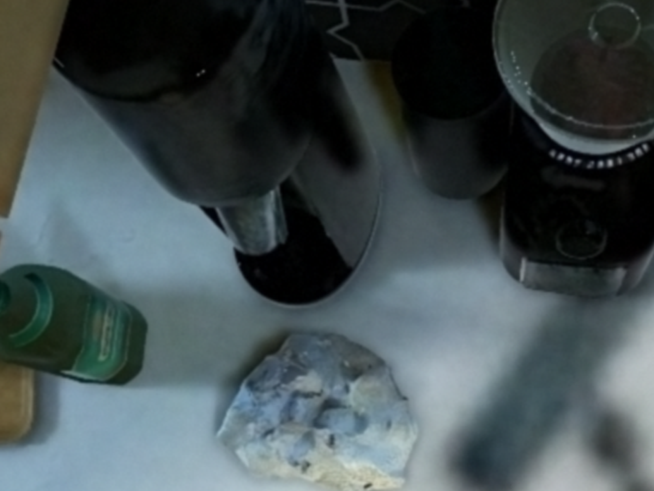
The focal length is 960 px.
Input: How far from the camera would you say the black grinder at x=598, y=60 is?
(1) 0.625 meters
(2) 0.368 meters
Output: 1
Input: I need the actual distance from the green bottle at x=76, y=337 to the point at x=486, y=440, not the on-screen one.
(1) 0.595 meters
(2) 0.356 meters
(3) 0.995 meters
Output: 2
Input: Depth-wise, which is further back, the point at x=18, y=134 or the green bottle at x=76, y=337?
(1) the point at x=18, y=134
(2) the green bottle at x=76, y=337
Output: 2
Input: For this image, determine the depth of the point at x=347, y=284.
(1) 2.231 meters
(2) 1.405 meters
(3) 0.885 meters
Output: 3
Input: is the point at x=397, y=201 further away than 0.6 meters from cam
(1) Yes
(2) No
Output: 1
Input: Along the viewing direction, how far away is the point at x=486, y=440?
(1) 4.898 meters
(2) 0.827 meters
(3) 2.707 meters
(4) 1.496 meters
Output: 2
Input: the depth at the point at x=86, y=134?
(1) 1.443 meters
(2) 0.972 meters
Output: 2
Input: How much is the distance from the point at x=337, y=457 to the black grinder at x=598, y=60?
(1) 0.386 meters
(2) 0.253 meters
Output: 1
